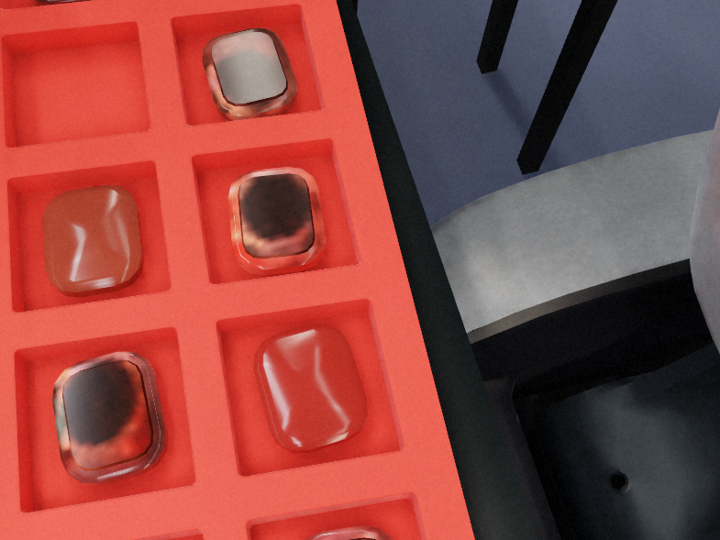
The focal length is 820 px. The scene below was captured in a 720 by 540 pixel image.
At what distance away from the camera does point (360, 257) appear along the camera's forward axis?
0.281 m

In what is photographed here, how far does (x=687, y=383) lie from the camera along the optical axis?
0.737 metres

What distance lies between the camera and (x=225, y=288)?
0.275 m

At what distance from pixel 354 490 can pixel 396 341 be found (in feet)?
0.162

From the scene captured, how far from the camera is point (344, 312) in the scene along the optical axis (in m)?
0.284

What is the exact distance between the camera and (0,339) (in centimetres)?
26.4

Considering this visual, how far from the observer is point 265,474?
0.251 meters

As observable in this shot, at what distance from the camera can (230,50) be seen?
1.040ft

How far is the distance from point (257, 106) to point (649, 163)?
0.588 metres

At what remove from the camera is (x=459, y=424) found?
28.3cm

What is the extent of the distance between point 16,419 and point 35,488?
0.89 inches

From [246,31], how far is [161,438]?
0.161 metres

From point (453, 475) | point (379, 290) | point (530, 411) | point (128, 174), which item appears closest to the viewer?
point (453, 475)

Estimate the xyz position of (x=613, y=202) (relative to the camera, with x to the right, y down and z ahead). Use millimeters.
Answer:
(237, -64, 769)

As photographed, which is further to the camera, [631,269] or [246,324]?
[631,269]

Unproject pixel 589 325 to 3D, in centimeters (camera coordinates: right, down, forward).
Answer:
(21.0, 5.1, 75.3)

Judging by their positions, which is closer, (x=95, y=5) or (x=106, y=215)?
(x=106, y=215)
